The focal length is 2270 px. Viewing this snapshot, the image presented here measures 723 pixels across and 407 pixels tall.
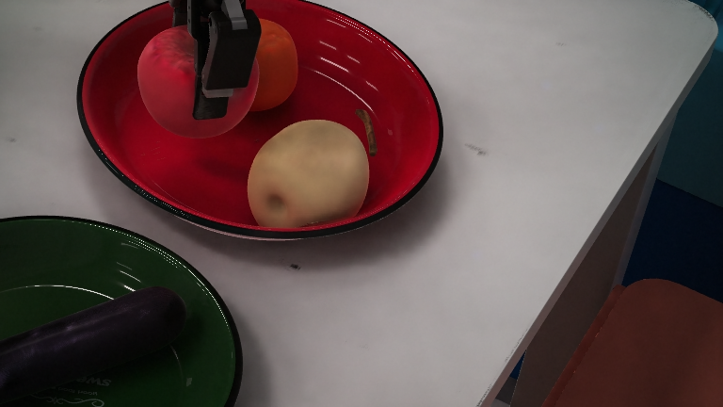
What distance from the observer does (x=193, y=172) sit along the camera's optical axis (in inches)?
59.29

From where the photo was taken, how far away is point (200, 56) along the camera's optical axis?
1405 millimetres

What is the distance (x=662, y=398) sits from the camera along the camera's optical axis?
1705 mm

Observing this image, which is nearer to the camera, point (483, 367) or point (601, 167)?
point (483, 367)

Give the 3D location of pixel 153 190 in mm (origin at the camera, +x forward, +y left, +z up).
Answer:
(1485, 136, 8)

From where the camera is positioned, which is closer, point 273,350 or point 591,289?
point 273,350

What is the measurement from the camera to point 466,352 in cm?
142.9

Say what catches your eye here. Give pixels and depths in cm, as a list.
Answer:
- purple eggplant [139,336]: 134.7 cm
- red apple [175,65]: 143.3 cm

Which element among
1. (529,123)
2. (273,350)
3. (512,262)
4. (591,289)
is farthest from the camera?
(591,289)

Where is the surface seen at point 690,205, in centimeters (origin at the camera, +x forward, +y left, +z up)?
(194.3, -28.1, -0.2)

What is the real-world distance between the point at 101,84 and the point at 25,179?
88 millimetres

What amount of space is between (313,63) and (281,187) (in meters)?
0.183

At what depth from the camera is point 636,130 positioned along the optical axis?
5.294ft

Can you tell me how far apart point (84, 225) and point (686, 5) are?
1.809 ft

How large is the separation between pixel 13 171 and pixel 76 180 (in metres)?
0.041

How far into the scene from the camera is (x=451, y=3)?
1688 mm

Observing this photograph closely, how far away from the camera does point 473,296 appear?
1.467 metres

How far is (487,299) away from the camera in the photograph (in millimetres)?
1467
